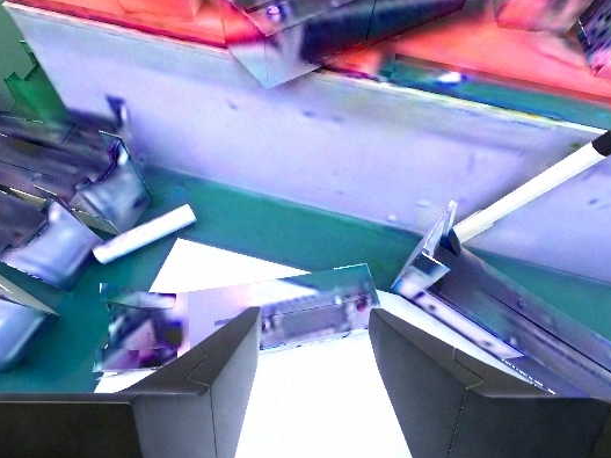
[request] What depth does the camera see the surface at [95, 263] at in m? Round it. Just the number.
[reply] 0.21
[request] Can you tell how far the surface at [564, 408] is from the camera in m? Round it. Just the number.
[reply] 0.04
[request] Determine whether the surface at [443, 400] or the surface at [206, 202] is closer to the camera.
[reply] surface at [443, 400]
